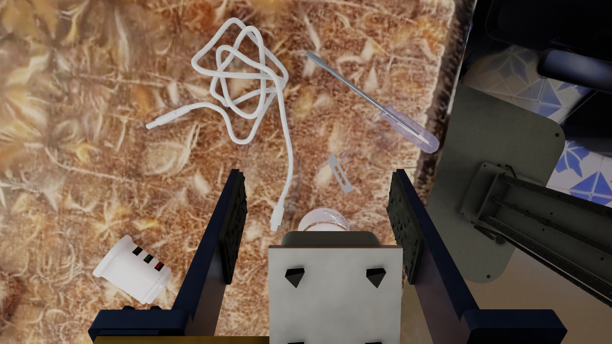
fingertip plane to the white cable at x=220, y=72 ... 138 mm.
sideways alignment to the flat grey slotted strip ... 21 mm right.
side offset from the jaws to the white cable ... 75 mm left.
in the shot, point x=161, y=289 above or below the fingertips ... Below.
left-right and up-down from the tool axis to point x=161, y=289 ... 142 mm left, then 166 mm down.
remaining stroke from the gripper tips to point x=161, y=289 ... 80 mm.
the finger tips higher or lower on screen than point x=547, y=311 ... Higher.
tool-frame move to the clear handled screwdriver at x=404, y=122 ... 83 mm right, then 27 mm down, then 150 mm forward.
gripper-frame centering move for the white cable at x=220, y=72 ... 75 mm left, then 22 mm up.
